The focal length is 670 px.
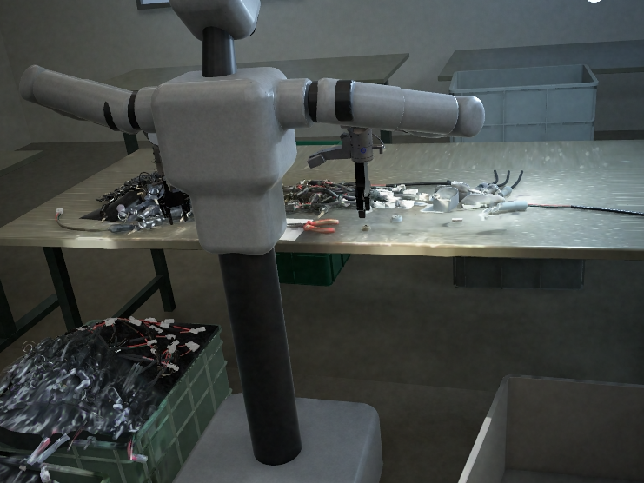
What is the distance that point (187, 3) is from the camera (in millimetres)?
1298

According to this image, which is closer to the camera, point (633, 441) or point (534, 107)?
point (633, 441)

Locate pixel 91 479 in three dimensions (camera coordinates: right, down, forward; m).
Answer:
(-0.595, 0.614, 1.726)

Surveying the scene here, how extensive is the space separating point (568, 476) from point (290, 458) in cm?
82.4

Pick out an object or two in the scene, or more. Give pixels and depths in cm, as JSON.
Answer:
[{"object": "pale grey cylinder", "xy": [523, 206], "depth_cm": 182.3}, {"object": "red handled pliers", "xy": [308, 226], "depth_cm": 184.3}, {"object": "dark gray cable connector", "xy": [115, 228], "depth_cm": 197.5}]

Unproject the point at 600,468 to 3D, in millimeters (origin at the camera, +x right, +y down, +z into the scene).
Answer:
(787, 643, 1896)

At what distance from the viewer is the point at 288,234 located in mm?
1840

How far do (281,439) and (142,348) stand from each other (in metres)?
0.608

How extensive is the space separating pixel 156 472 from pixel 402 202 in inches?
41.52

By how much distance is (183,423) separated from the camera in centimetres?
209.1

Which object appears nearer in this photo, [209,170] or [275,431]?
[209,170]

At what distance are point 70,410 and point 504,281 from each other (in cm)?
189.2

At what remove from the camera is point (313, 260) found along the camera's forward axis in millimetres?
3133

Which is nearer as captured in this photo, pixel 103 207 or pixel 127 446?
pixel 127 446

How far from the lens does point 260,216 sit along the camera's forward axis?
4.653 feet

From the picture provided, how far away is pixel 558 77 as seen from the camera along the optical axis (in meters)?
2.912

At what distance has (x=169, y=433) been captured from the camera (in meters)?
2.006

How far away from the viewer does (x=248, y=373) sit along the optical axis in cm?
161.2
